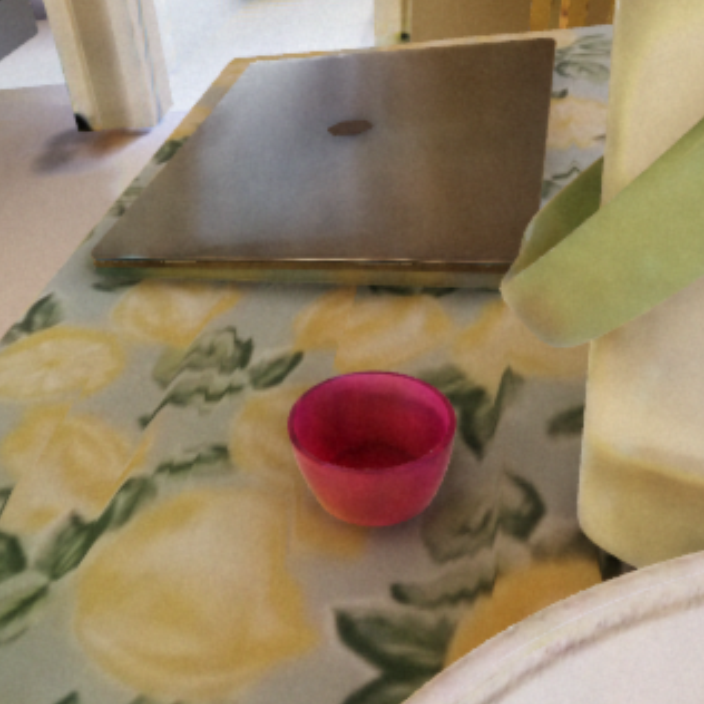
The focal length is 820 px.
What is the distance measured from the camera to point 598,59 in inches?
27.23

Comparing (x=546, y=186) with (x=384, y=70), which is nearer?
(x=546, y=186)

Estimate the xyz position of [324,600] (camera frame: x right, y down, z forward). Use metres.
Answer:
(-0.009, 0.084, 0.270)

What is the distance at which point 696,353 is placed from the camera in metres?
0.21

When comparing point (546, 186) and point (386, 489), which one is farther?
point (546, 186)

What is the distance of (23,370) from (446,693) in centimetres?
30.5

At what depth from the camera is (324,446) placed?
0.32 meters

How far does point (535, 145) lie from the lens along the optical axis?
52.5 centimetres

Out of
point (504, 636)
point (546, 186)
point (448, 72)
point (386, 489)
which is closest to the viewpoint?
point (504, 636)

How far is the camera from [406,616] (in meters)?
0.26

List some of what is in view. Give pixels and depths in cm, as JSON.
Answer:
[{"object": "magenta cup", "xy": [350, 442], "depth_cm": 33.0}, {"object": "grey laptop", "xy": [373, 181], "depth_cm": 50.7}]

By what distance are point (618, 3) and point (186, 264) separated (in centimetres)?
30.6

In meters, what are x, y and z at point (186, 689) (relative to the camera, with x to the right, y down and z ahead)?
(-0.051, 0.106, 0.242)

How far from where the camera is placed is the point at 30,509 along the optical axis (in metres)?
0.31

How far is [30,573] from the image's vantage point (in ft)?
0.93

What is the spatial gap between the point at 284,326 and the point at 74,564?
17.1 cm

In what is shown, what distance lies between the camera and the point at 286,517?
11.97 inches

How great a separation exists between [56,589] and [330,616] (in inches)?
3.97
